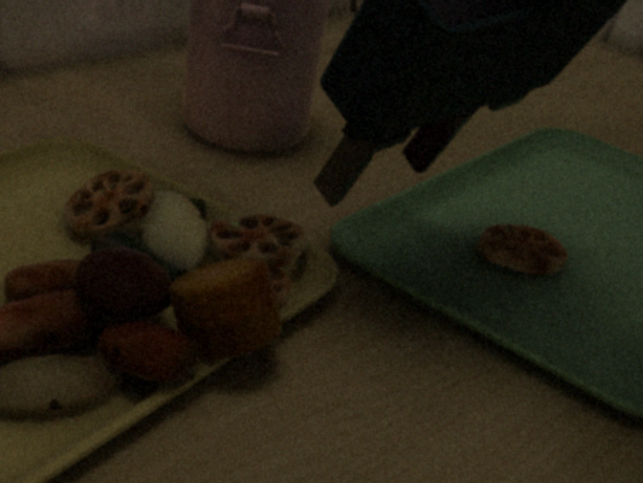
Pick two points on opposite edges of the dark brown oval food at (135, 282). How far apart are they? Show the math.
Physical size ≈ 4.4 cm
Edge pixels: (75, 289), (170, 279)
Size in the image = √((170 − 75)² + (289 − 279)²) = 96 px
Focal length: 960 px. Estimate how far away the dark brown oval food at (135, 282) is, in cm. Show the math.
Depth = focal length × physical size ÷ size in the image = 960 × 4.4 ÷ 96 = 44.0 cm
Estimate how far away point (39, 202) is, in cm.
55.2
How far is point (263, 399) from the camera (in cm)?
44.1
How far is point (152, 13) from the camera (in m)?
0.77
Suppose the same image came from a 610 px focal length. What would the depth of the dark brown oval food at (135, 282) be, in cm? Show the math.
Depth = focal length × physical size ÷ size in the image = 610 × 4.4 ÷ 96 = 28.0 cm
